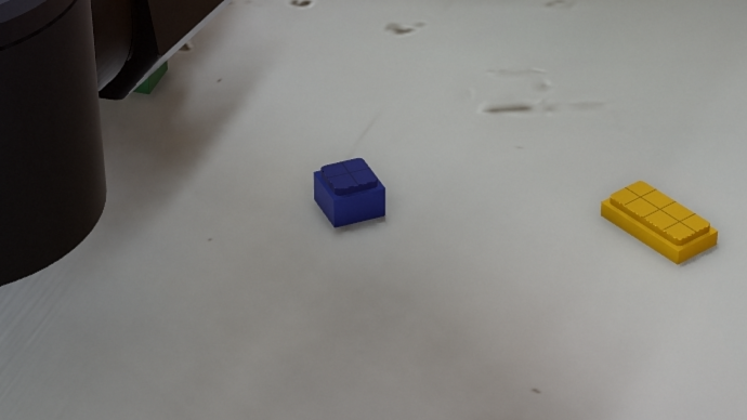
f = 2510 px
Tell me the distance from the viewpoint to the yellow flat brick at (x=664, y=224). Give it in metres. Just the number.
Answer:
1.42
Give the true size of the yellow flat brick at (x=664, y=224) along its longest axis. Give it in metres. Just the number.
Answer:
0.06
